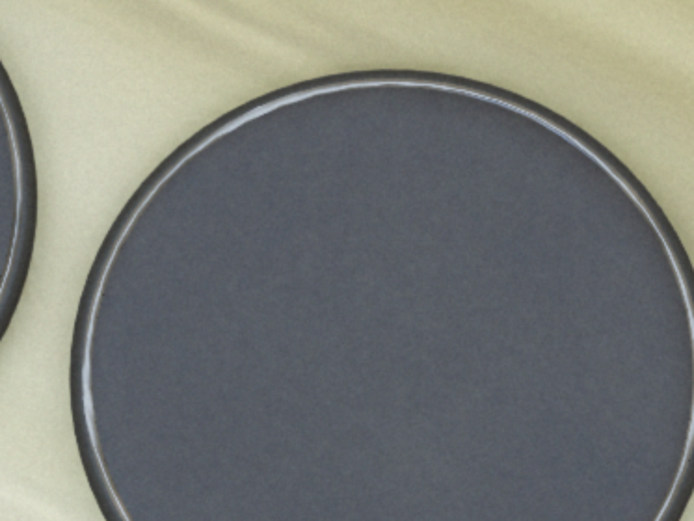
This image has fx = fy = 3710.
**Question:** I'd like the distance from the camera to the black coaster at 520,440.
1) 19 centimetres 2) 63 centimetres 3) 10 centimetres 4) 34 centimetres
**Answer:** 2)

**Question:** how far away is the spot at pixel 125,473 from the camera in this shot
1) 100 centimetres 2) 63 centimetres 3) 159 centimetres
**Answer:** 2)

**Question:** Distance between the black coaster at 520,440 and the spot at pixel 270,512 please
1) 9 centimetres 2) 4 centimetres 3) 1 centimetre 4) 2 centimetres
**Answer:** 2)

